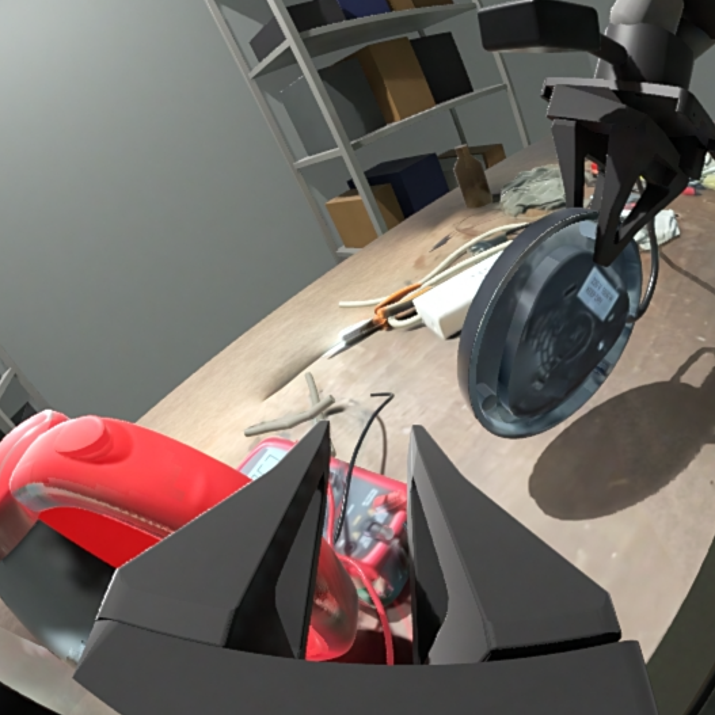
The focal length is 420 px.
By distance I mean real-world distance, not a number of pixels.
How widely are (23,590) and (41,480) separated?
68 millimetres

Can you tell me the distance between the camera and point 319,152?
4.645 feet

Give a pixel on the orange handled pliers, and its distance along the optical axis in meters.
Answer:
[387,308], 0.512 meters

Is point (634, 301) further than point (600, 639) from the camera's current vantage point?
Yes

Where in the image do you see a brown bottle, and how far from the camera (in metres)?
(475, 189), 0.718 metres

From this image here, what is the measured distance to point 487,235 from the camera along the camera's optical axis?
60.9 cm

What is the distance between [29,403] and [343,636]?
152.0cm

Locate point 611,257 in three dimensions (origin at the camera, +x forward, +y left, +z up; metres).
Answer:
(0.203, -0.144, 0.059)

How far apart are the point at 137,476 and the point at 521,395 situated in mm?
208

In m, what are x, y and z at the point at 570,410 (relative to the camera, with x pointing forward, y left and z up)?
(0.276, -0.156, -0.038)

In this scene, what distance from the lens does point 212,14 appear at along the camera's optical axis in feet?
3.794

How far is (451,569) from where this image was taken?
0.188 ft

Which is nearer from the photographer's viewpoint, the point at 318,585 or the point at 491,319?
the point at 318,585

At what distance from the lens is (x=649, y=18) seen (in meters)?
0.130

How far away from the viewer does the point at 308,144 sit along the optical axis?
1433 millimetres

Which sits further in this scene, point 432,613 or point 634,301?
point 634,301

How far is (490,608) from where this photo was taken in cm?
4.2

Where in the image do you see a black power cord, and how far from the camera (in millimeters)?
[647, 296], 259 millimeters

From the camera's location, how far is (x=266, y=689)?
0.034 meters

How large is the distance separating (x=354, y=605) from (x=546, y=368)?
6.80 inches
